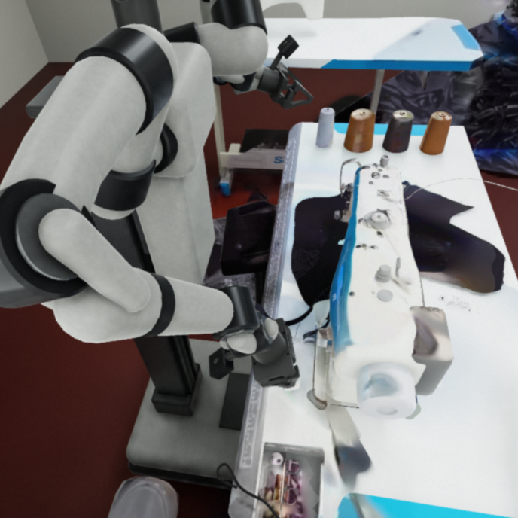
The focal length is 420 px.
the handwheel - width (inches) ... 3.0
the handwheel camera range (inches) ... 21.4
range the brown thread cone seen at (x=437, y=126) to the black thread cone seen at (x=394, y=144) (inches) ... 4.6
